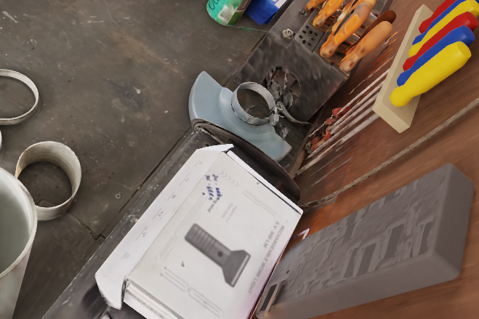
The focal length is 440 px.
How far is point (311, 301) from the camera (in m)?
0.339
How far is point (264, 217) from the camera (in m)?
0.466
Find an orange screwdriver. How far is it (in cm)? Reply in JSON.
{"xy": [360, 10], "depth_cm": 60.2}
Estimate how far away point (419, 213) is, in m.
0.281
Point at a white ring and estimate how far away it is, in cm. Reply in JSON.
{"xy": [19, 75], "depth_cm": 57.4}
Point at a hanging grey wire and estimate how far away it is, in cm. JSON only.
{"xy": [399, 155], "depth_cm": 42.1}
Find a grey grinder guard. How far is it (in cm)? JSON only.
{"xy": [216, 97], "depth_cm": 70.4}
